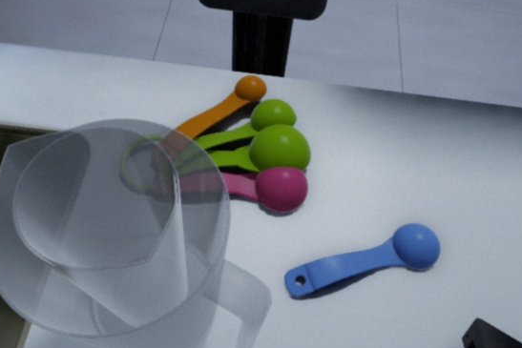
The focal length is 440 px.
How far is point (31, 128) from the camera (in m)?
0.335
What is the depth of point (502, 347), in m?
0.207
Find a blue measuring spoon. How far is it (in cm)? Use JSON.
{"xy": [408, 253], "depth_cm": 29.3}
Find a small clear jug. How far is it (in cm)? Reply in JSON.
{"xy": [79, 207], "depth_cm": 20.1}
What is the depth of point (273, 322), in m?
0.275
